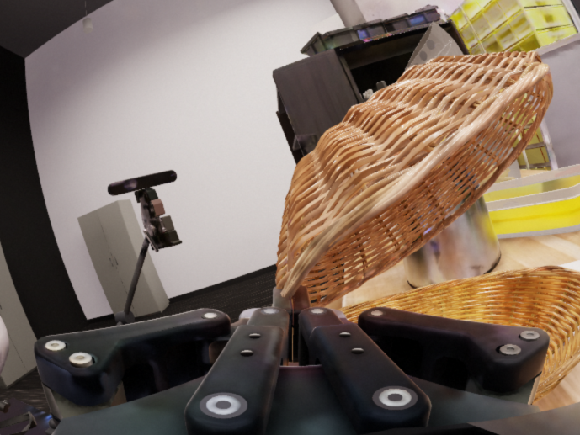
Which one is more in the foreground, the brown basket at (380,177) or the spot at pixel (321,154)?

The brown basket at (380,177)

Please determine how far apart the brown basket at (380,177) and the spot at pixel (447,83) are. Roughly is fine.

5 centimetres

Range to the spot at pixel (424,301)? Roughly is fine.

28 centimetres

Now determine: the spot at pixel (447,83) or the spot at pixel (479,188), which is farther from the camera?

The spot at pixel (479,188)

